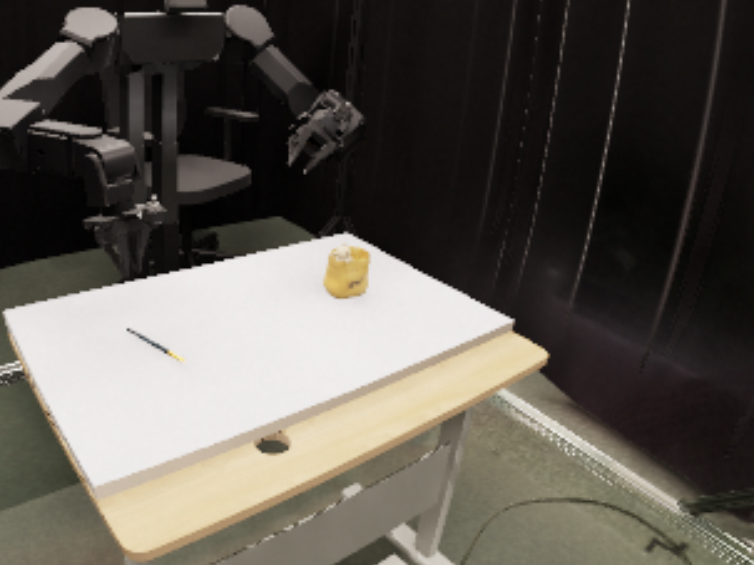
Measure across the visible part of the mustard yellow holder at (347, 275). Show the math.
Physical span ≈ 9.8 cm
Edges: (344, 298), (349, 246)
Apparent span = √((349 − 344)² + (298 − 246)²) = 52 px
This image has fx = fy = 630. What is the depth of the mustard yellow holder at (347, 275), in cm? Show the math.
Depth = focal length × physical span ÷ apparent span = 630 × 9.8 ÷ 52 = 118.7 cm
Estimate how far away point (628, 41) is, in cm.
166.8
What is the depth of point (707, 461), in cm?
167.5
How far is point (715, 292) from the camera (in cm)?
163.6
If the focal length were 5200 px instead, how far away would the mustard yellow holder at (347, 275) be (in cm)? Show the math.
Depth = focal length × physical span ÷ apparent span = 5200 × 9.8 ÷ 52 = 980.0 cm
